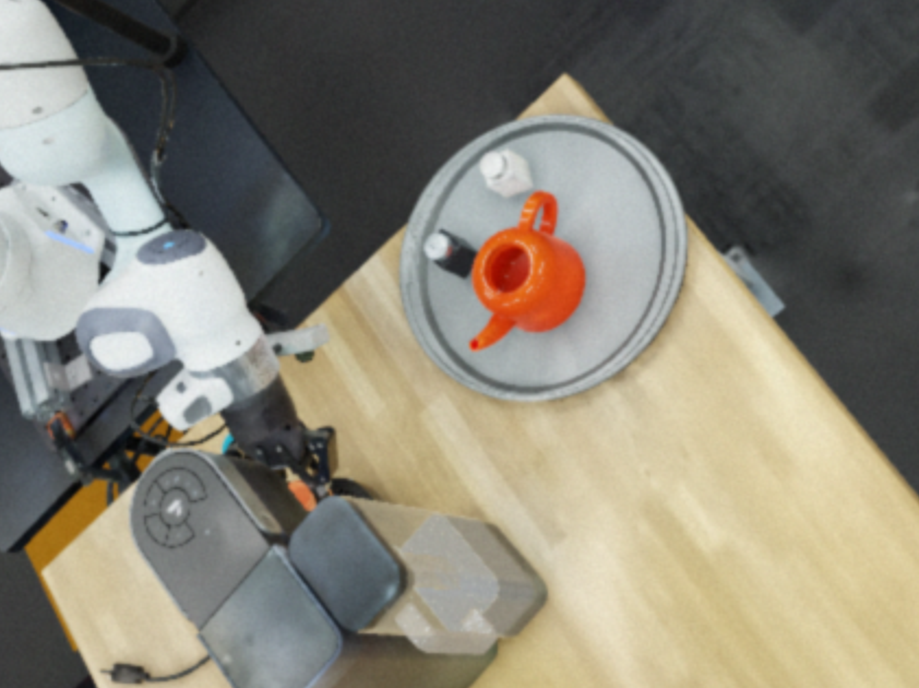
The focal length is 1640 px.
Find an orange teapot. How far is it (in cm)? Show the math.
Pixel: (522, 258)
Opposite edges: (472, 281), (575, 251)
Span in pixels = √((575 − 472)² + (281 − 251)²) = 107 px
True span ≈ 12.0 cm
Depth = focal length × true span / span in pixels = 1640 × 12.0 / 107 = 183.9 cm
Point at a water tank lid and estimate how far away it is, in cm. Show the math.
Pixel: (348, 542)
Opposite edges: (314, 590), (381, 536)
Span in pixels = √((381 − 314)² + (590 − 536)²) = 86 px
True span ≈ 8.3 cm
Depth = focal length × true span / span in pixels = 1640 × 8.3 / 86 = 158.3 cm
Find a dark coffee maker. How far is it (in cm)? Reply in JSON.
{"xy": [232, 575], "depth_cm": 155.1}
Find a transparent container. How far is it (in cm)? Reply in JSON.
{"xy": [442, 597], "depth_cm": 154.3}
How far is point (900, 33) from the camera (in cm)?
249.8
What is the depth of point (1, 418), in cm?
212.3
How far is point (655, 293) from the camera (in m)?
1.75
